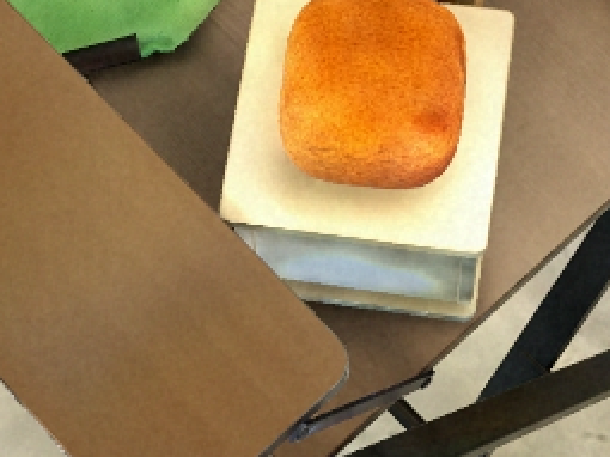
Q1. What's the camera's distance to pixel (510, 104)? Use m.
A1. 1.42 metres

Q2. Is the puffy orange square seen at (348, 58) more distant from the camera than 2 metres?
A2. No

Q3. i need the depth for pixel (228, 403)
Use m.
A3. 1.23 metres

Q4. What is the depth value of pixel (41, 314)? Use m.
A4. 1.25 metres

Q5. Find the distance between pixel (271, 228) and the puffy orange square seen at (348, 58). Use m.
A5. 0.11 metres

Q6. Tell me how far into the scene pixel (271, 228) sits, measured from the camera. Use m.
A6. 1.28 metres

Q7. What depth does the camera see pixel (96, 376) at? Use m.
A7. 1.23 metres

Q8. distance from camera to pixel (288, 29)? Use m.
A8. 1.32 metres

